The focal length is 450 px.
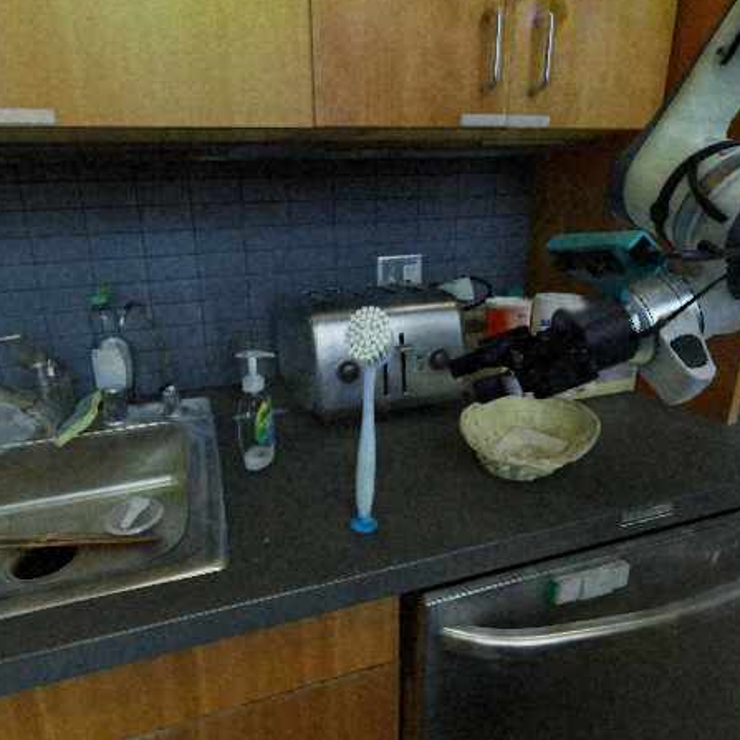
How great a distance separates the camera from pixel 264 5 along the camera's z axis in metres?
0.53

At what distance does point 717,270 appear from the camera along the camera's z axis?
1.435ft

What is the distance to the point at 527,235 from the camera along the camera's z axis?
3.721 ft

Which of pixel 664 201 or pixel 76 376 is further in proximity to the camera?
pixel 76 376

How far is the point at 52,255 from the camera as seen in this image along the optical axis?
754 millimetres

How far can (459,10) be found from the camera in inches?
24.46

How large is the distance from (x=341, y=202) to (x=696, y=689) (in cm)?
98.6

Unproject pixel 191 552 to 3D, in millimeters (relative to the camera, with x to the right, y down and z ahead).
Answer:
(-199, 198, 479)

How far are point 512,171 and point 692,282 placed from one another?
71.5 cm

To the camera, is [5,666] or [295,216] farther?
[295,216]

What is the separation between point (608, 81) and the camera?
748mm

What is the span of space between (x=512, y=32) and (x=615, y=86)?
20.7 centimetres

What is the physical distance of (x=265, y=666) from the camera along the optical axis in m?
0.48

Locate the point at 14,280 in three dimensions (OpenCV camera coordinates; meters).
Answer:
(-0.663, -0.166, 0.742)

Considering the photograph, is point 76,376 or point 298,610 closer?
point 298,610

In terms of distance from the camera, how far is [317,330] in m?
0.71

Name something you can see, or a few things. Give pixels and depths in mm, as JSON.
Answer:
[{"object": "thin water filter tap", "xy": [169, 398], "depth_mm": 788}, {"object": "pale yellow basket bowl", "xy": [502, 416], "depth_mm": 751}]

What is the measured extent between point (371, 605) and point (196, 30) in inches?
27.91
